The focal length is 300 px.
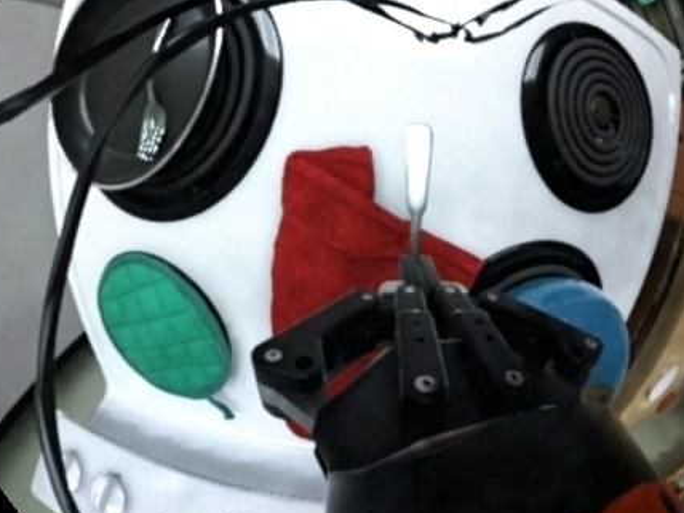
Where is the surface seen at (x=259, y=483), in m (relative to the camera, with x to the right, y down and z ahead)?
(-0.106, 0.284, 0.292)

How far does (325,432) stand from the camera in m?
0.064

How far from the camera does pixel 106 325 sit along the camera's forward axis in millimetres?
297

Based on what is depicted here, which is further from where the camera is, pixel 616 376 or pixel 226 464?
pixel 226 464

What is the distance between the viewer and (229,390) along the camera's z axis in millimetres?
335

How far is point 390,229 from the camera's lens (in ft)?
0.772

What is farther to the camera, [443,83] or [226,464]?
[226,464]

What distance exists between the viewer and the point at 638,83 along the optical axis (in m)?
0.158

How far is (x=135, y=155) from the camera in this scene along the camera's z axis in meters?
0.215

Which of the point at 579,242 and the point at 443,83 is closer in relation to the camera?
the point at 443,83

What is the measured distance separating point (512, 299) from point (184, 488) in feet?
1.157

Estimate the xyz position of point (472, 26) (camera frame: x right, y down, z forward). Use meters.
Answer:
(0.102, -0.183, 0.173)

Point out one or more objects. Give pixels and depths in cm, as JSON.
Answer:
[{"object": "green round pot holder", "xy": [162, 345], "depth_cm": 28.4}, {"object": "metal utensil", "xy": [152, 112], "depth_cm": 19.9}]

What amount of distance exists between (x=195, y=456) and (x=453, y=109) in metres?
0.488

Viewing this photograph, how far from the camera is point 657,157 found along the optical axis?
0.190 m

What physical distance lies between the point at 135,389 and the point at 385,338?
0.443 meters

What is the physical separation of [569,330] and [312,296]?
0.197 metres

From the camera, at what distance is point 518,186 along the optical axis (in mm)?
222
